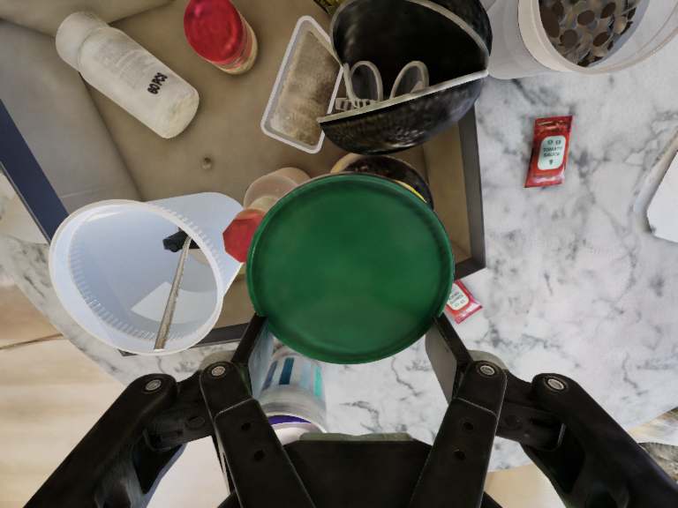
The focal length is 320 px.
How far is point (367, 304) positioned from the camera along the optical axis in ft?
0.452

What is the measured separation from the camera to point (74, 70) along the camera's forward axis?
0.290 meters

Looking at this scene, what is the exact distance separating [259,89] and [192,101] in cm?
6.2

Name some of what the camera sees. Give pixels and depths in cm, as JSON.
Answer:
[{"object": "white pill bottle", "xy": [131, 63], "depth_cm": 25.0}, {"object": "green lid", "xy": [310, 273], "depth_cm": 13.3}, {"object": "clear plastic tray", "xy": [312, 49], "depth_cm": 28.6}, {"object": "small red packet", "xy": [554, 168], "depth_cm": 31.9}]

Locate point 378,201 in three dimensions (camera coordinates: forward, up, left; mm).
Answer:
(122, 20, -15)

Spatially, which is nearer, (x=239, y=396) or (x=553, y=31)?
(x=239, y=396)

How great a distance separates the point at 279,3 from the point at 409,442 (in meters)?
0.339

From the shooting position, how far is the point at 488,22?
147mm

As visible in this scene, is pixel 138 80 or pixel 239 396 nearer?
pixel 239 396

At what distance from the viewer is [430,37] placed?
8.15 inches

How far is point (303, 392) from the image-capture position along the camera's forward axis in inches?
12.50

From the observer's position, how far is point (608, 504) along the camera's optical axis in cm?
8.1

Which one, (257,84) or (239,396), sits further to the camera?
(257,84)

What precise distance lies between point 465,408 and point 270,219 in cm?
9.1

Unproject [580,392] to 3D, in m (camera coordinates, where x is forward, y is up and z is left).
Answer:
(0.094, -0.041, -0.072)

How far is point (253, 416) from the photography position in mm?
81

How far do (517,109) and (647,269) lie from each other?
0.815 feet

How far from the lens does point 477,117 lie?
1.017 ft
